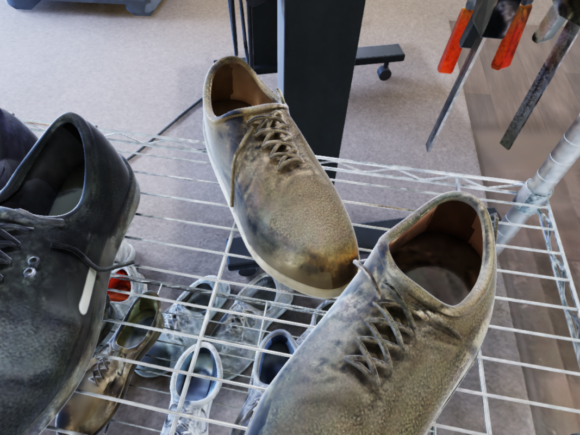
Question: Where along the depth axis is the brown shoe seen at column 411, row 362, counting from the camera? I need it in centimetres.
Answer: 26.5

Question: Where along the depth axis is the black shoe seen at column 21, row 312, counting from the camera? I need it in centimetres.
Answer: 27.9

Question: Where along the depth axis is pixel column 459, row 66, counting from the camera? I need it in centimetres.
Answer: 163.0

Question: Where along the depth axis is pixel column 490, row 26, counting from the camera? I need it in centimetres.
Answer: 40.1

Question: Where along the depth axis is pixel column 238, row 330, counting from the camera? I need it in centimetres.
Answer: 86.0

Question: Where along the depth axis is pixel column 446, row 278, counting from the camera? I need it in centimetres.
Answer: 34.6

Question: how far pixel column 238, row 330 from the black shoe seen at column 21, row 312
I need it in centimetres.
Answer: 61.3

Question: So how far is pixel column 459, row 66 from the brown shoe seen at column 411, row 362? I need it in centimetres.
Answer: 165.0

